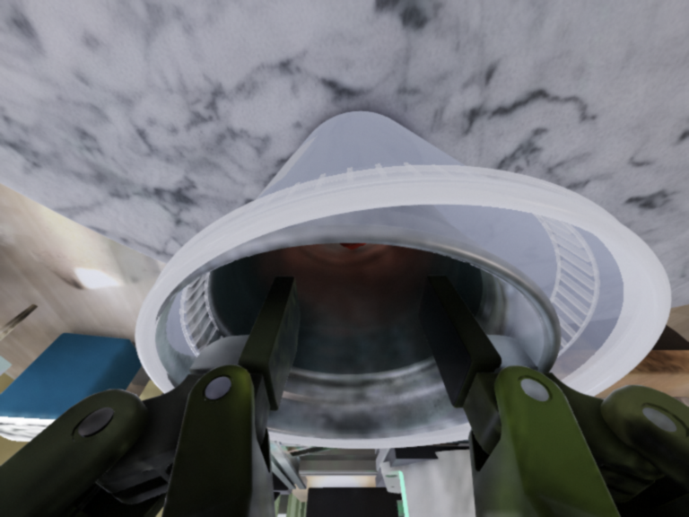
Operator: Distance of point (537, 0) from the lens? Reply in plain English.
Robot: Point (537, 0) sits about 11.4 centimetres away.
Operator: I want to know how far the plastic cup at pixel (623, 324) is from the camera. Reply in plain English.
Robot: Its depth is about 5.2 centimetres.
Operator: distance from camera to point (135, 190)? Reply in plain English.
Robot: Roughly 17.5 centimetres from the viewpoint.
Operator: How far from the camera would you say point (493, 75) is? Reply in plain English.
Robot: The depth is 13.3 centimetres.
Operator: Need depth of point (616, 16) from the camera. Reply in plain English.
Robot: The depth is 11.8 centimetres.
